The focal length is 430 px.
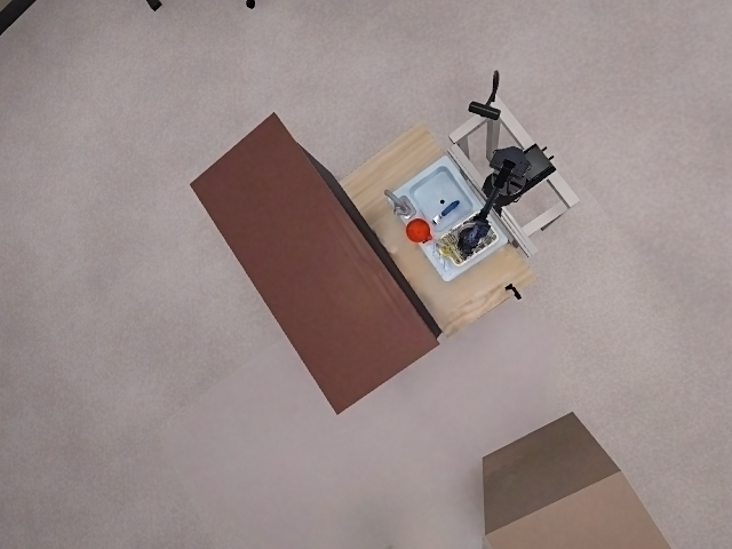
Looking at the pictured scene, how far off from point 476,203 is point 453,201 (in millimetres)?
102

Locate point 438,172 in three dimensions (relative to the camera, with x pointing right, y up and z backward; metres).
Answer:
(0.277, 0.391, -1.653)

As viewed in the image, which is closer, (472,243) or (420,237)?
(472,243)

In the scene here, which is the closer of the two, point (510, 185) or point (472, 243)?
point (472, 243)

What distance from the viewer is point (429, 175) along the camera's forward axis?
163.5 centimetres

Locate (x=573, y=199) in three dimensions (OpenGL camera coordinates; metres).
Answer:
(0.739, 0.267, -1.543)

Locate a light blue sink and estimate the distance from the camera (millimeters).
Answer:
(445, 188), 1658 millimeters

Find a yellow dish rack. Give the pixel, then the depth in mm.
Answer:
(450,249), 1620 mm

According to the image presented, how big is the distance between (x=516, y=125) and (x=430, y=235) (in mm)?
518

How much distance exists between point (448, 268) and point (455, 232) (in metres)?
0.160

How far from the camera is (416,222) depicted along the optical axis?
1.618 m

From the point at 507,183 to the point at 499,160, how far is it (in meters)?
0.280

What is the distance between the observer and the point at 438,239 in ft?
5.221

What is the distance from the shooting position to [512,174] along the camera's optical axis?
4.045ft

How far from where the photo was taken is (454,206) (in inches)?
64.20

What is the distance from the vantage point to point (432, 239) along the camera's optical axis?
1570 mm

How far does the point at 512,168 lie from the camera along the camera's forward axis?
123.7cm

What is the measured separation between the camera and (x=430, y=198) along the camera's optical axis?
5.478ft

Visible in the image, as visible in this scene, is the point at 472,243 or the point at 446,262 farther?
the point at 446,262
